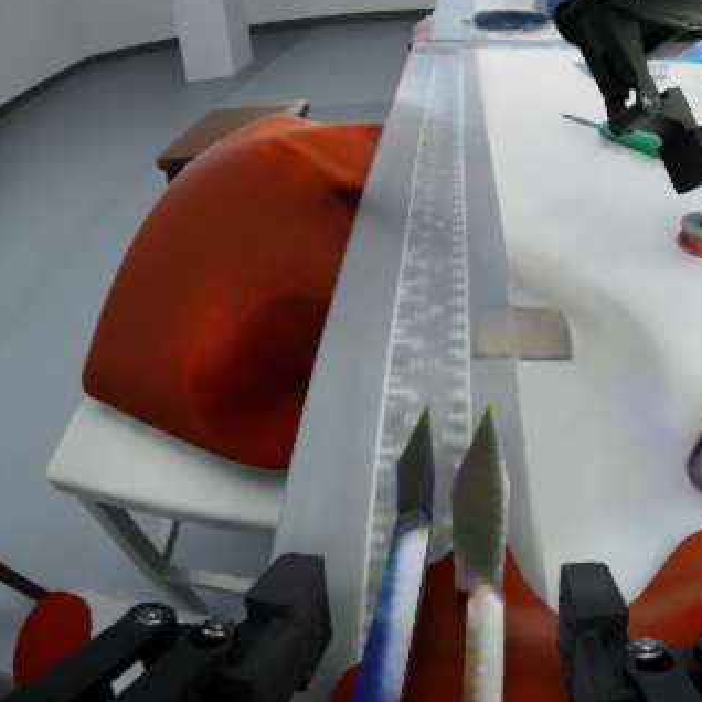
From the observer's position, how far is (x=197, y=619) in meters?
0.58

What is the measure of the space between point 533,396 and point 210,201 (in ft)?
1.80

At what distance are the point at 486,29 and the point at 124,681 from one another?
87.6 centimetres

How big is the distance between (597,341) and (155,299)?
20.52 inches

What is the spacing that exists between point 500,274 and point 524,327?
2.8 cm

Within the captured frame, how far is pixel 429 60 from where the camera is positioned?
1.319ft

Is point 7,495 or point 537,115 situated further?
point 7,495

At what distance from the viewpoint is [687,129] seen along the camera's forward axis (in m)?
0.13

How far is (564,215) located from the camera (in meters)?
0.20

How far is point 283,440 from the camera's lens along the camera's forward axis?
46.9 centimetres

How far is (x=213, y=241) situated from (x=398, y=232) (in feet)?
1.36

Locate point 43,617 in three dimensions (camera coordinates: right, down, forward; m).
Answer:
(-0.101, 0.086, 0.136)

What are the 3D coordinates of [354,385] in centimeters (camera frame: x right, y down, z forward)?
(0.1, 1.0, 15.3)

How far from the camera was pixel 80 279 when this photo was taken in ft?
5.42

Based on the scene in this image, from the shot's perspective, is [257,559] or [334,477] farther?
[257,559]

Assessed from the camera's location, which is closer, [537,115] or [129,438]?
[537,115]

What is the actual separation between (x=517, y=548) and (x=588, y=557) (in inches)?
0.63

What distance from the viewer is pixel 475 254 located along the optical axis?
0.19 m

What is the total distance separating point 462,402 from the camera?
0.465 ft

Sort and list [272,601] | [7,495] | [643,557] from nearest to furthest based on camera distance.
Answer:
[272,601]
[643,557]
[7,495]

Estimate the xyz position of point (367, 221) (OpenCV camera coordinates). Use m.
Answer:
(0.006, -0.054, 0.217)

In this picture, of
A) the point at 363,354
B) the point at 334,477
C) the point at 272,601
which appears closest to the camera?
the point at 272,601

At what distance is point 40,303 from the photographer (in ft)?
5.21
